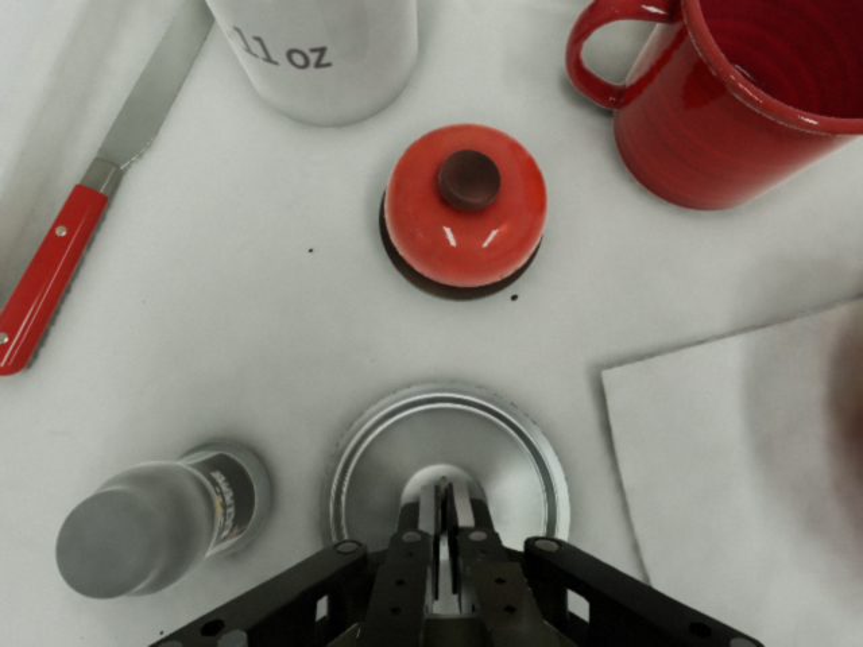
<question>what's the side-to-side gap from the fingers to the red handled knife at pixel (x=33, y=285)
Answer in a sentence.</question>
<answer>That's 17.0 cm to the left.</answer>
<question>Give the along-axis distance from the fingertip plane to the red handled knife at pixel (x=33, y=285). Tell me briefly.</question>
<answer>Still 2.7 cm.</answer>
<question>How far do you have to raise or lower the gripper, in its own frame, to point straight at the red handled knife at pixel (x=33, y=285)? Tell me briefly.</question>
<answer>8.2 cm up.</answer>
